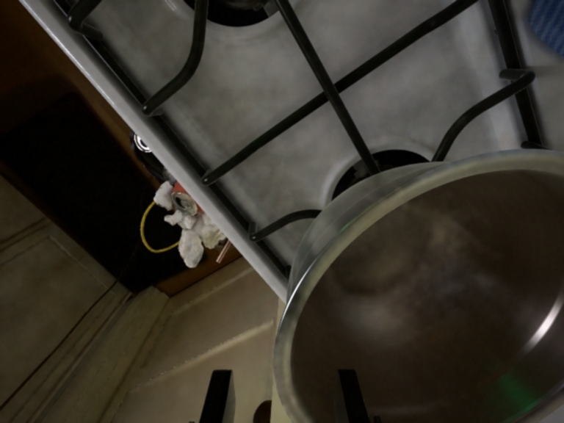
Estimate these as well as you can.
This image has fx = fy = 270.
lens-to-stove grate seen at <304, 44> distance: 15.3 cm
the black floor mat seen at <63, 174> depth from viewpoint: 119.9 cm
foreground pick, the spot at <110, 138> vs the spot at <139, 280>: The spot at <110, 138>
